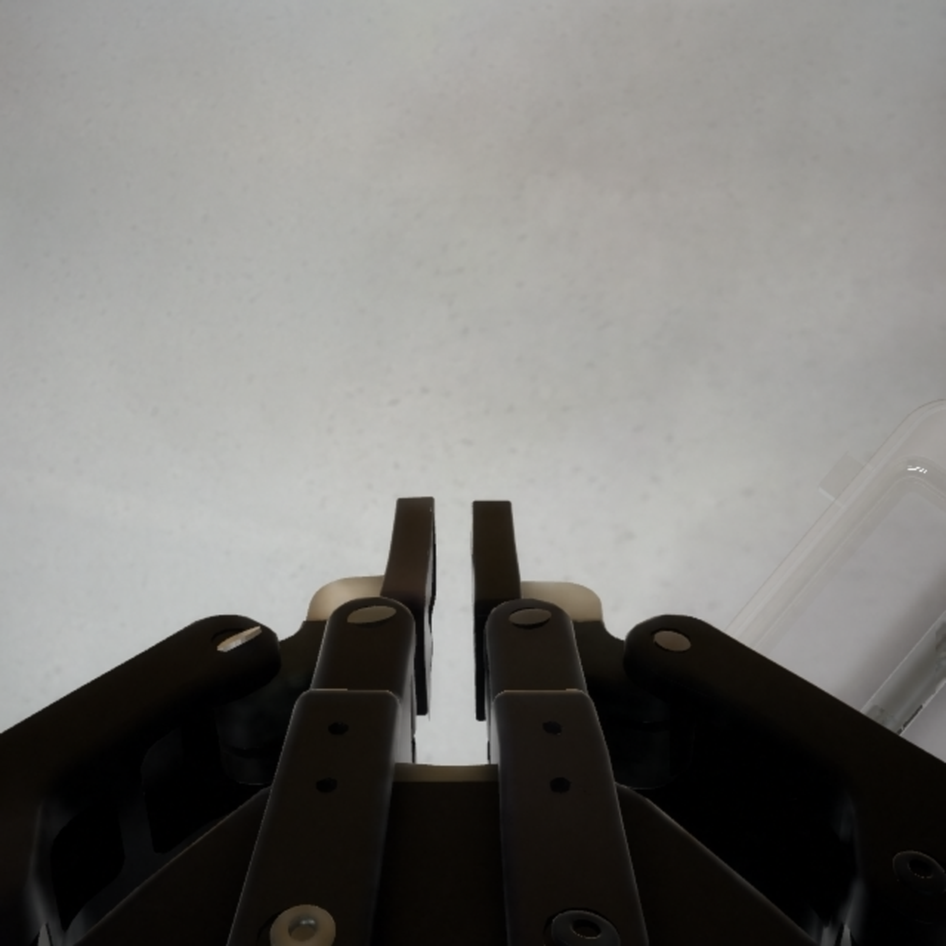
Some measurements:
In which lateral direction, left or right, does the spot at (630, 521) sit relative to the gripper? right
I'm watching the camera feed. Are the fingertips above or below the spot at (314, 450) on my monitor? below
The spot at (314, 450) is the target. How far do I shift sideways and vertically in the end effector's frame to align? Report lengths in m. left 0.072m, down 0.101m
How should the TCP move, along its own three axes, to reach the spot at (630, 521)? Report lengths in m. right 0.071m, down 0.115m, forward 0.236m
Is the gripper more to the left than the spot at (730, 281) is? yes
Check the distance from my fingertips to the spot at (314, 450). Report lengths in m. 0.309m
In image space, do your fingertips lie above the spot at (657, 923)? yes
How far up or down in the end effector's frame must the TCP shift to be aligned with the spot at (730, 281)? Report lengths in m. down 0.023m
